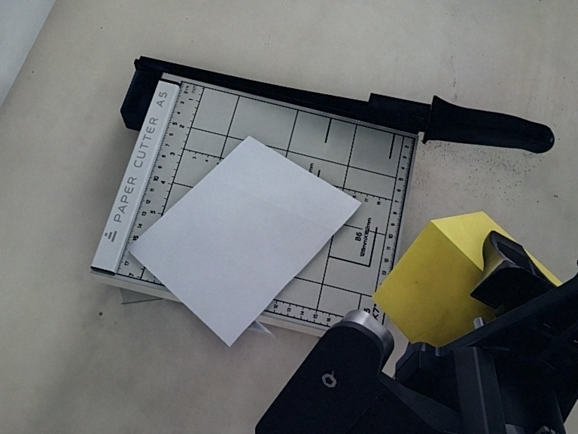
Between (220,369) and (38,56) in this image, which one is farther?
(38,56)

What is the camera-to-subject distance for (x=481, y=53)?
553 mm

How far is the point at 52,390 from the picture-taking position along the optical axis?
1.374 feet

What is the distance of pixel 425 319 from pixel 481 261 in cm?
4.3

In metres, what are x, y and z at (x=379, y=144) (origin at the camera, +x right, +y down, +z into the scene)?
(0.074, -0.060, 0.470)

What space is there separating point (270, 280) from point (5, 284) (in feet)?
0.674

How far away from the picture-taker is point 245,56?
528 mm

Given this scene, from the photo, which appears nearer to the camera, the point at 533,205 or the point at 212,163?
the point at 212,163

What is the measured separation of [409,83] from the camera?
0.534 meters

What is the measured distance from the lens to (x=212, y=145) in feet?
1.501

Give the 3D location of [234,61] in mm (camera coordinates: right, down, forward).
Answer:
(-50, -142, 525)

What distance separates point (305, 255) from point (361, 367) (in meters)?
0.232

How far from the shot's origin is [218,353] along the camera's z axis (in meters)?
0.438

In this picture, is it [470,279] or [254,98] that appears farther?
[254,98]

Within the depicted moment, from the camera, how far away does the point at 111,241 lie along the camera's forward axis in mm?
414

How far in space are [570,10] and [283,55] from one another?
29.9 centimetres

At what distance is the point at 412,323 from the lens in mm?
308
